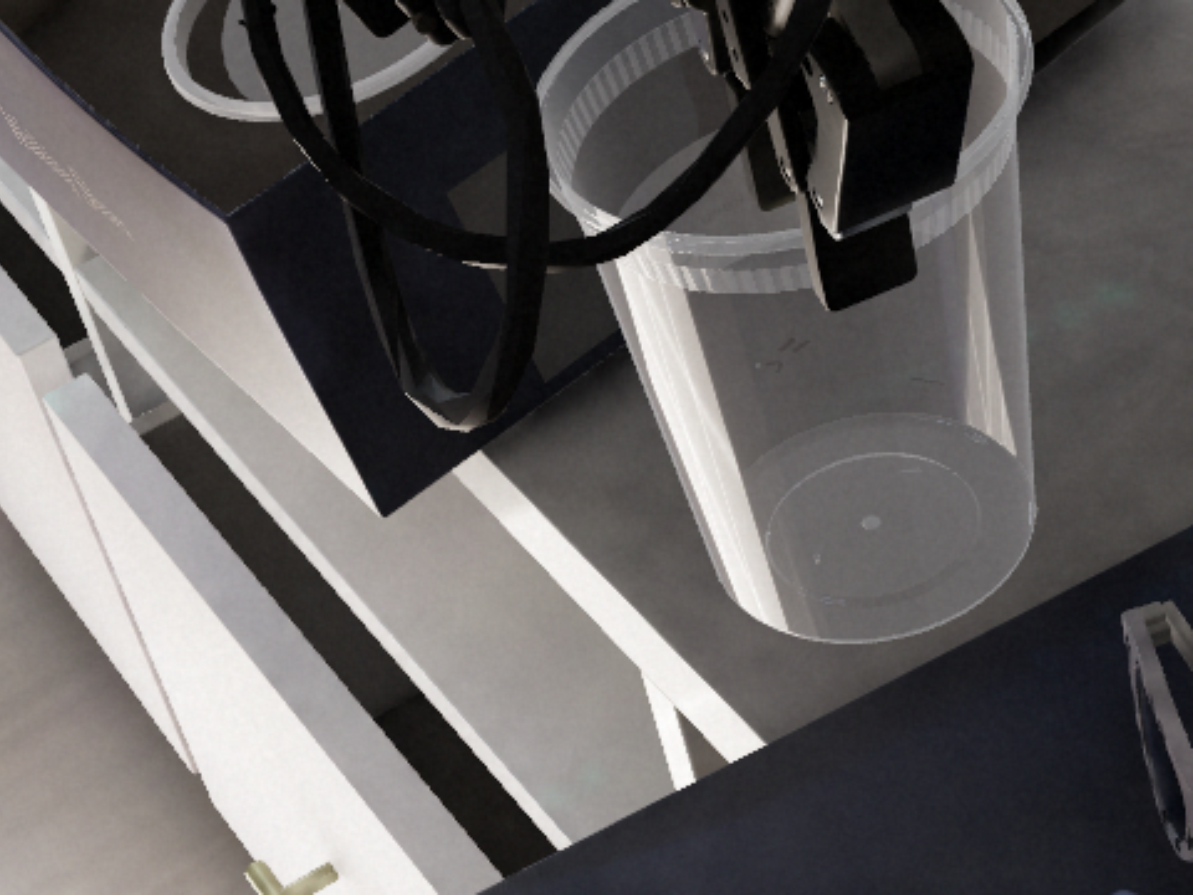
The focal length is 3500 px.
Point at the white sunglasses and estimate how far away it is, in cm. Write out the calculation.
Pixel: (1154, 630)
Edge pixels: (1154, 602), (1183, 859)
Span in pixels = √((1183 - 1154)² + (859 - 602)²) = 259 px
Actual span ≈ 5.6 cm
Distance = focal length × actual span / span in pixels = 3500 × 5.6 / 259 = 75.7 cm
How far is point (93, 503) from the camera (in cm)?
146.0
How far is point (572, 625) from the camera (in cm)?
119.1
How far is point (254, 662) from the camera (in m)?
1.288
